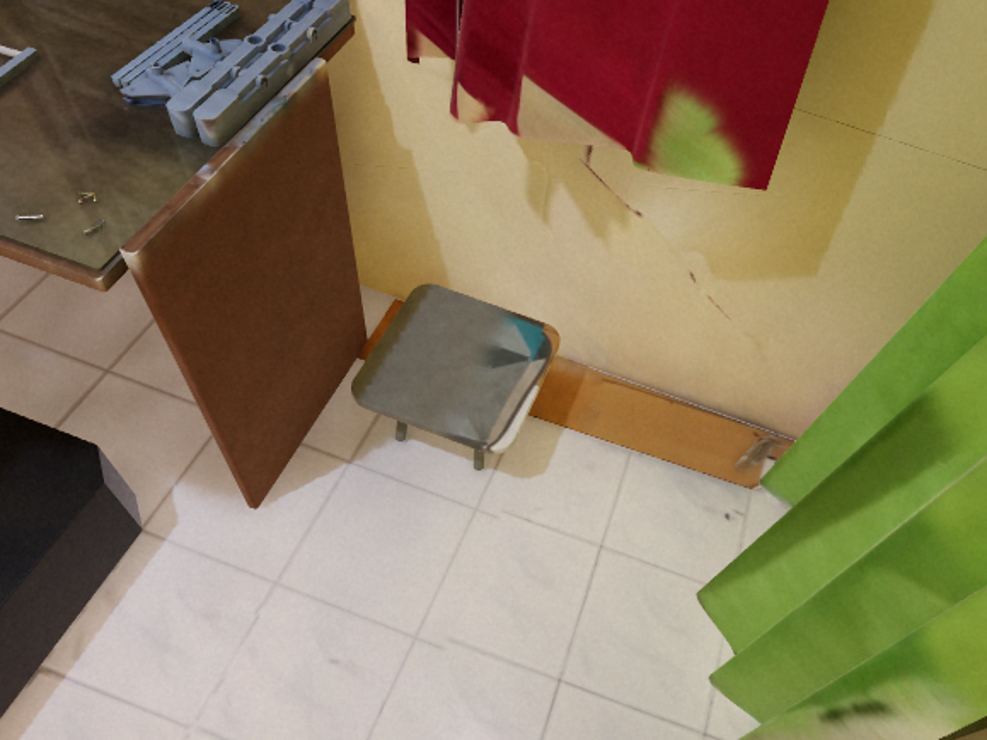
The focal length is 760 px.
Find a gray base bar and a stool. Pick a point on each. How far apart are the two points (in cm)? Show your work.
Gray base bar: at (174, 106), depth ≈ 113.2 cm
Stool: at (437, 353), depth ≈ 172.0 cm
Difference in the image plane ≈ 43.2 cm
Depth difference = 172.0 - 113.2 = 58.8 cm
Distance = √(difference in the image plane² + depth difference²) = √(43.2² + 58.8²) = 73.0 cm
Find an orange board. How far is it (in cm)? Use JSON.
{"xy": [588, 398], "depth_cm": 193.9}
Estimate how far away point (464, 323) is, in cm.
178.0
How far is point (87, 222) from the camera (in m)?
1.048
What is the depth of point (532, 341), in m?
1.777
